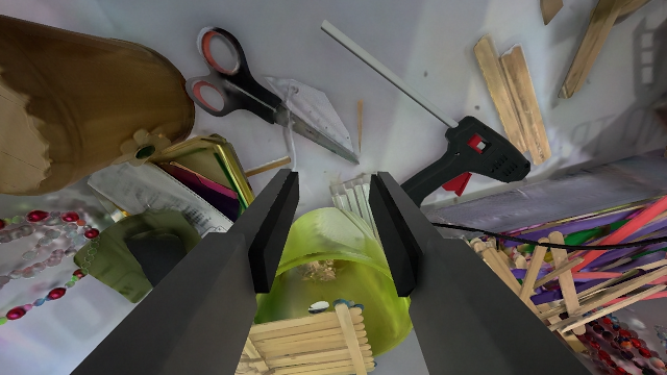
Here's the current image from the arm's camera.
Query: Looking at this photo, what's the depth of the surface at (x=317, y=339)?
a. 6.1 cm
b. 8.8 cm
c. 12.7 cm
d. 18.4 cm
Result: d.
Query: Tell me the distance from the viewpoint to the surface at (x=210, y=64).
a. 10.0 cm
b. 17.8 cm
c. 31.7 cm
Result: b.
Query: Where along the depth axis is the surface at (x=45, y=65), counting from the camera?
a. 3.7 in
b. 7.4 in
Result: a.
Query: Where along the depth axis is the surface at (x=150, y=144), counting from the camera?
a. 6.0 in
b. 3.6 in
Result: a.
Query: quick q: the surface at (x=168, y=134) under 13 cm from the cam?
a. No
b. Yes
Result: a.
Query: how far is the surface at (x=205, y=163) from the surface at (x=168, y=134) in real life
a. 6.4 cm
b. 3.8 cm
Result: b.
